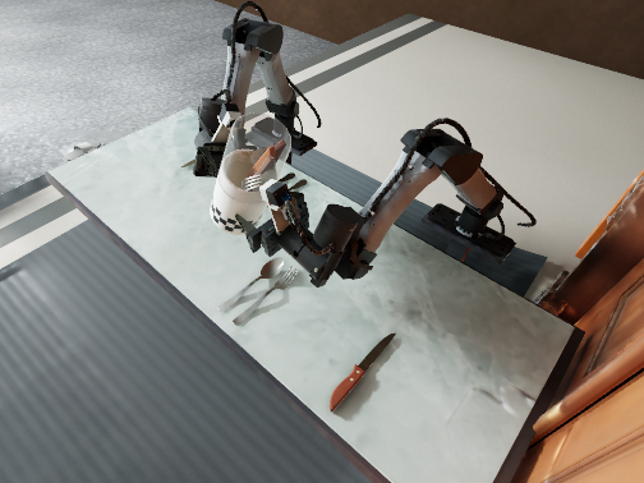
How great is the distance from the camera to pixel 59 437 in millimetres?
902

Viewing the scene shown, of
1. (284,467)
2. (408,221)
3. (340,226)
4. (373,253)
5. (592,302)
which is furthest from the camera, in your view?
(408,221)

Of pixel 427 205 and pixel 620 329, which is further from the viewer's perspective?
pixel 427 205

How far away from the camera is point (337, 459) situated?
96.3cm

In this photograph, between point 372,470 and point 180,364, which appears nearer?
point 372,470

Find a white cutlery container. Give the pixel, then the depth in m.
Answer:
[228, 206], 0.769 m

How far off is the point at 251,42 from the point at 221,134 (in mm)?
223

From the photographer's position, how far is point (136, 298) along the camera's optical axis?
3.921 feet

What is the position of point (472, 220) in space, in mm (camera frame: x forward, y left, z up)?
(1035, -346, 49)

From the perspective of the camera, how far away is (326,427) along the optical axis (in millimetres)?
708

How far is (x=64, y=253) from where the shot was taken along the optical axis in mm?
1281

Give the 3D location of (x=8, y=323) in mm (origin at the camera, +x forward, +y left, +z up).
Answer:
(1082, 900, -237)

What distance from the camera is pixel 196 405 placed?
1000mm

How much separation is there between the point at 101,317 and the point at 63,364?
0.533 ft

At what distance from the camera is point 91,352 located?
1058 millimetres

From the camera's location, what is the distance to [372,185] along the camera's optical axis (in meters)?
1.72

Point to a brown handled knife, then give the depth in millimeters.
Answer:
(343,386), 749 millimeters

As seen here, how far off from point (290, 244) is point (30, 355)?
0.85 metres
